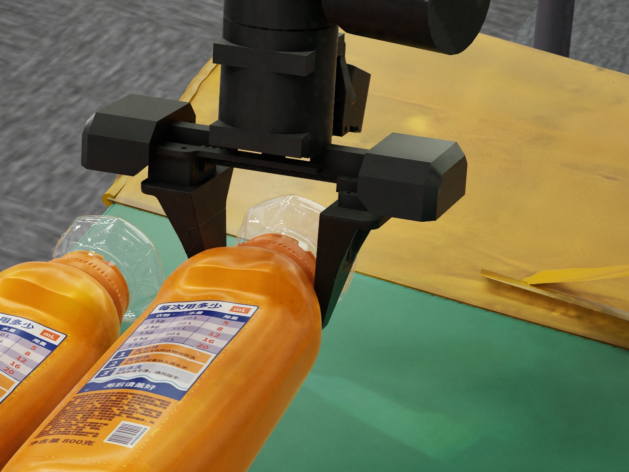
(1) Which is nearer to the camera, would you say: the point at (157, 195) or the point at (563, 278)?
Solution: Looks like the point at (157, 195).
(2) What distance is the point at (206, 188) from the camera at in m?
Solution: Roughly 1.26 m from the viewpoint.
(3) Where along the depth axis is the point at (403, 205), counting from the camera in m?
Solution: About 1.21 m.
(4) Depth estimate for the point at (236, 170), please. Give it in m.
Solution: 1.58 m or so.
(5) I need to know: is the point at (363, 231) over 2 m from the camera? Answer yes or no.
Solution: no
